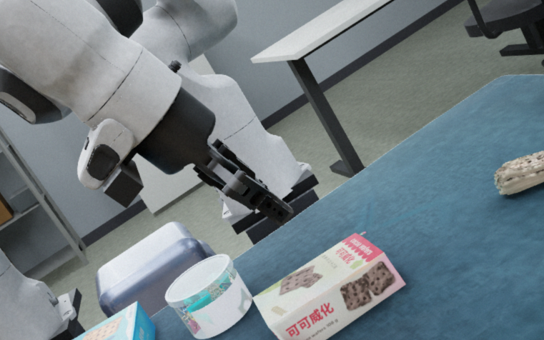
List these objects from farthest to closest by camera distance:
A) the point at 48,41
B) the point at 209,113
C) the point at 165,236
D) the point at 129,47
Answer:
the point at 165,236 → the point at 209,113 → the point at 129,47 → the point at 48,41

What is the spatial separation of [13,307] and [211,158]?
69.3cm

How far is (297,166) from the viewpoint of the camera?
4.061ft

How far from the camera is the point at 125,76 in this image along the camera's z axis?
588mm

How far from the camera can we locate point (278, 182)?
1197 mm

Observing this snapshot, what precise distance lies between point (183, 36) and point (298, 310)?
566 millimetres

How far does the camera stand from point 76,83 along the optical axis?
58.2 cm

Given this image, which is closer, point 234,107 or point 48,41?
point 48,41

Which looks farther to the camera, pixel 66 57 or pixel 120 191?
pixel 120 191

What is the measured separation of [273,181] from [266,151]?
0.181 ft

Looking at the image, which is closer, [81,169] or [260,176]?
[81,169]

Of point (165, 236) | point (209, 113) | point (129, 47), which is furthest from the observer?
point (165, 236)

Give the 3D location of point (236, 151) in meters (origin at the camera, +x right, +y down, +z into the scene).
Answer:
(-0.060, -0.032, 1.178)

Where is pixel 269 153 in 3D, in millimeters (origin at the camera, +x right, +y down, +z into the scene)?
(-4, -29, 1202)

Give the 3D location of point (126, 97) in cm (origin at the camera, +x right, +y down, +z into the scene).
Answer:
(-12.5, -6.2, 59.0)

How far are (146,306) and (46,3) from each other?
0.769m

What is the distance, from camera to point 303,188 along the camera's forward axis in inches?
47.59

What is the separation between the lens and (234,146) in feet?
3.858

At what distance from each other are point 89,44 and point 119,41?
0.103 feet

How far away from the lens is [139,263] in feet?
4.115

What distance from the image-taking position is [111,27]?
605mm

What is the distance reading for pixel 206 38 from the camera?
1155 mm

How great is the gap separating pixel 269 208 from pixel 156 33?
0.527 meters
